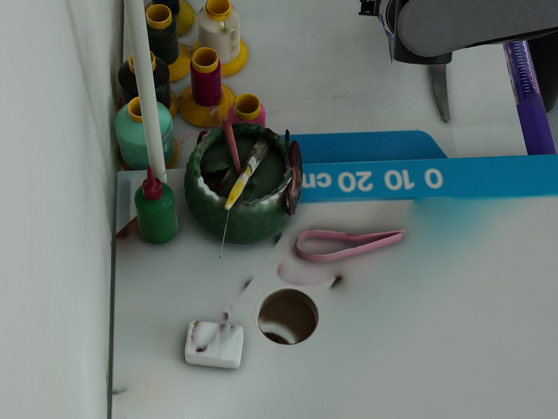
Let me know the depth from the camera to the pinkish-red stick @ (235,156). 104.3 centimeters.
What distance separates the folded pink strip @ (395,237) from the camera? 107.0 centimeters.
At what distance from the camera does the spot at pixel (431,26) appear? 91.3 centimeters.
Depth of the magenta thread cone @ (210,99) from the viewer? 116.1 centimeters.
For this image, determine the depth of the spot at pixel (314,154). 116.5 centimeters.
